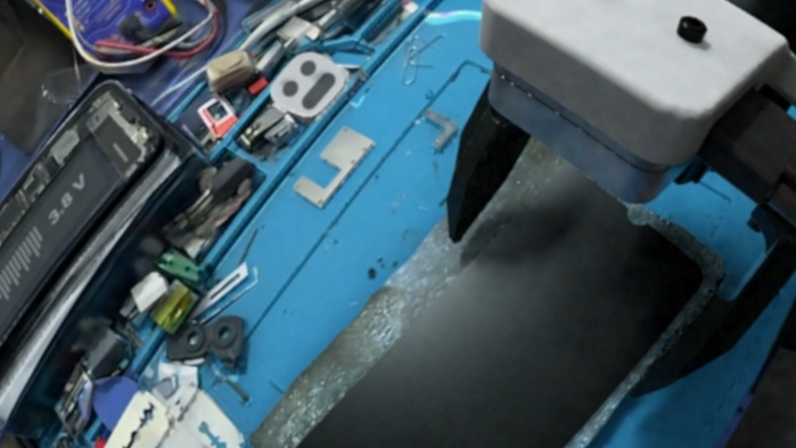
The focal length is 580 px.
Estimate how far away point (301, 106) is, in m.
0.264
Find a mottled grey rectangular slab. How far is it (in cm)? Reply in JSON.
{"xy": [288, 429], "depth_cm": 21.9}
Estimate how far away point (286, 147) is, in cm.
26.7
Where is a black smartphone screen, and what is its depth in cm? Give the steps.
Pixel: (561, 325)
Edge pixels: (427, 309), (568, 443)
Size in pixels = √((568 − 427)² + (443 − 309)²) = 195 px
Actual size ≈ 7.3 cm
Depth = focal length × actual size ÷ size in pixels = 580 × 7.3 ÷ 195 = 21.7 cm
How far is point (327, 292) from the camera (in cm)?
24.3
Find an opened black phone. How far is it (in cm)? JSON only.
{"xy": [9, 280], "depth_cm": 22.4}
